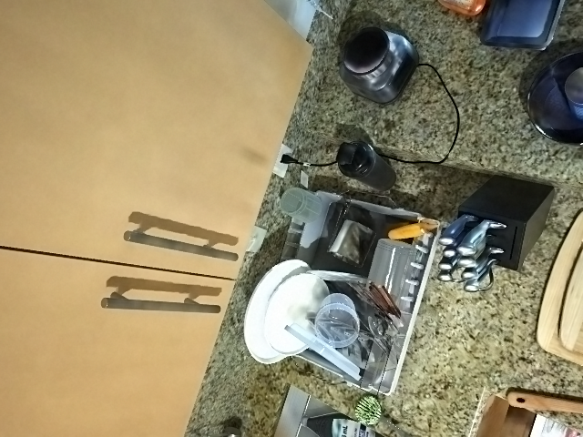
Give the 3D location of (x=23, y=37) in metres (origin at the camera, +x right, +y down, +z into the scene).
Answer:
(-0.244, -0.165, 0.453)

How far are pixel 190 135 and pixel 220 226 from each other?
0.497 feet

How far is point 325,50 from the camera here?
1.325 metres

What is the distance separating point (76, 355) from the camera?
1.931 feet

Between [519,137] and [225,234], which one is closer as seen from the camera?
[225,234]

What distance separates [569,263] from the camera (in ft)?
3.438

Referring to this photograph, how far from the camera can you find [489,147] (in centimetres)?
108.3

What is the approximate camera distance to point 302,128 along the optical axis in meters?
1.336

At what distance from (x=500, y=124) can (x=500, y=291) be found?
37.3 cm

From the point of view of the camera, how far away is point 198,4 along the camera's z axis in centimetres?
59.7

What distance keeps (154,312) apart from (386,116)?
2.612 feet

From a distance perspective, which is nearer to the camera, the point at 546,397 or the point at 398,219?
the point at 546,397

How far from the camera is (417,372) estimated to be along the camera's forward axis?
118.7cm

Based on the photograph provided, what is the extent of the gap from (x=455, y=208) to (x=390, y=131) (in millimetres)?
245

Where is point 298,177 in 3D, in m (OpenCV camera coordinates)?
(0.019, -0.115, 1.378)

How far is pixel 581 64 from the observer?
98.7 cm

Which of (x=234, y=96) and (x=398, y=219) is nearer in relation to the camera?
(x=234, y=96)

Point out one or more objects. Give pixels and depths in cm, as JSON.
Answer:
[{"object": "wooden spoon", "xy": [577, 408], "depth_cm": 98.6}, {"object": "glass", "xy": [297, 203], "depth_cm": 124.0}, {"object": "black knife block", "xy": [485, 203], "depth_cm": 99.5}]
